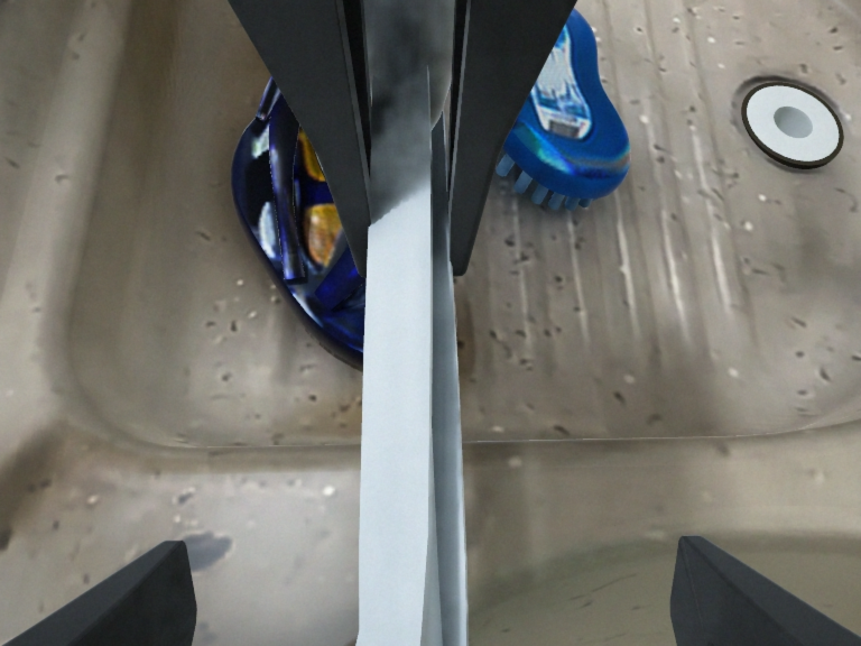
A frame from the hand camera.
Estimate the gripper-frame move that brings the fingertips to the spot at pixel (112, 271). You'd move 113 millimeters left, 20 millimeters down and 174 millimeters forward.
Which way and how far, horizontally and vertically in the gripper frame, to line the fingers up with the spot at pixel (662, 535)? The alignment correction needed for the spot at pixel (662, 535) in the gripper's own frame is 63 millimeters right and 62 millimeters down.
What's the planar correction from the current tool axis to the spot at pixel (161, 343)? Aligning the claw with the spot at pixel (161, 343) in the tool frame takes 100 millimeters left and 48 millimeters down.
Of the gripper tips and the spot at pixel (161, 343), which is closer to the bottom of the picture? The gripper tips are nearer the bottom of the picture than the spot at pixel (161, 343).
